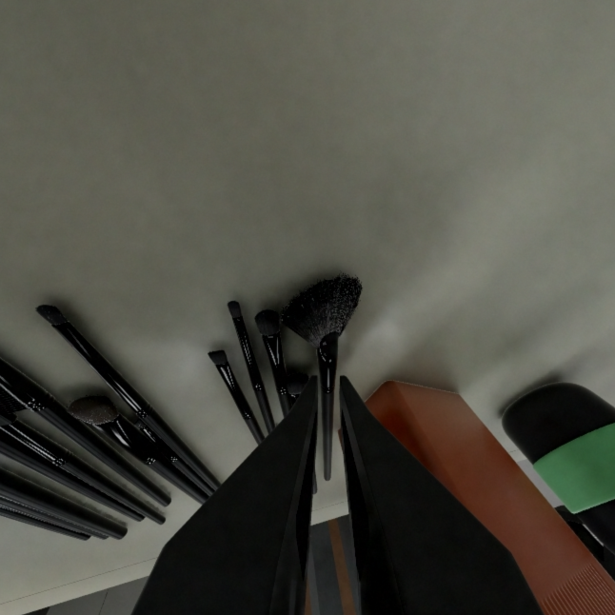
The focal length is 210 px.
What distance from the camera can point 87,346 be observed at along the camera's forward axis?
0.08 m

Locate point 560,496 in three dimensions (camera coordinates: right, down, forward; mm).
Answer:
(200, 148, 145)

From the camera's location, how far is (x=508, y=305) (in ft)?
0.35

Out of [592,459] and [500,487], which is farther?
[592,459]

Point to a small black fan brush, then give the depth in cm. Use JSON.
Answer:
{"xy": [318, 325], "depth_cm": 8.5}

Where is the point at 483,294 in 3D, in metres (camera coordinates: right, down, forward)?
(0.092, -0.006, 0.100)

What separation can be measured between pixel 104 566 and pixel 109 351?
33.0 cm

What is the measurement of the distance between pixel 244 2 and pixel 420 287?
0.10 metres

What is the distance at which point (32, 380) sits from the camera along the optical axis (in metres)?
0.09

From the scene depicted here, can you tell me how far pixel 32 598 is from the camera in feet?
0.84

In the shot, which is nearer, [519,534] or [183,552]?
[183,552]

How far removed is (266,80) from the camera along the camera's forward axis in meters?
0.05

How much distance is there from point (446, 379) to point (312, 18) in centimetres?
17.8

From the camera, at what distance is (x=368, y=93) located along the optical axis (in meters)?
0.05

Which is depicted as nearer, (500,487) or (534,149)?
(534,149)

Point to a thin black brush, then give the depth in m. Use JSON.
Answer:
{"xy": [203, 484], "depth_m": 0.155}

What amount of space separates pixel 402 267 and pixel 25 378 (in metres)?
0.15

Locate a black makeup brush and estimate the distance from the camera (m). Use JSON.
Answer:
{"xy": [91, 409], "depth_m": 0.093}

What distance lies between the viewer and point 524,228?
0.08 metres

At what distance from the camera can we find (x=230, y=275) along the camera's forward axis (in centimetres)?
7.7
